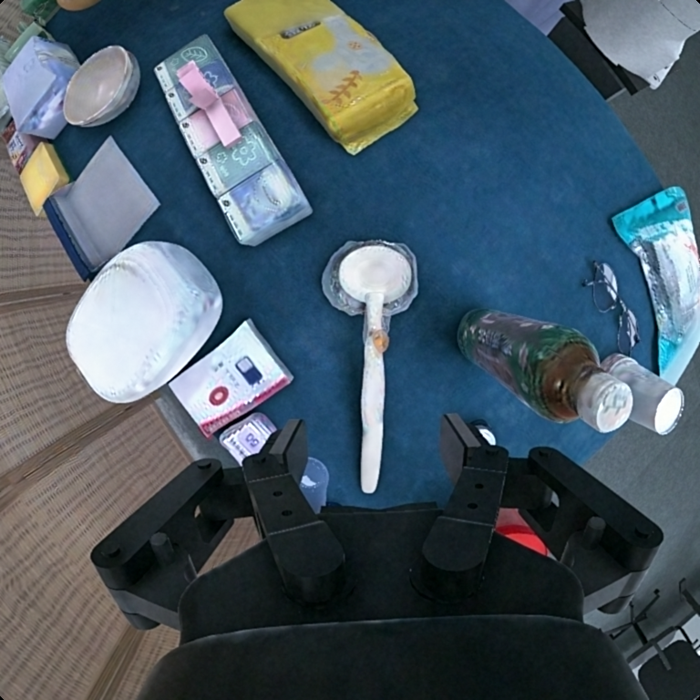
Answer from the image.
Can you tell how far the yellow package at [336, 67] is from the camera?
0.256 m
What's the camera depth reading for the white rounded container at [159, 311]?
0.240 m
Give the depth of the point at [458, 256] relative to the camera.
0.340 m
Of the bottle at [553, 374] and the yellow sponge at [38, 176], which has the smaller depth?
the bottle
Which is closest to the camera between the point at [221, 503] and the point at [383, 128]?
the point at [221, 503]
How far is the yellow sponge at [38, 176] away from the point at [523, 148]?
0.657 m
Identify whichever of the point at [523, 148] and the point at [664, 437] lies farther from the camera.
the point at [664, 437]
Is the point at [254, 411] less than 0.2 m from the camera? Return a boolean.
false
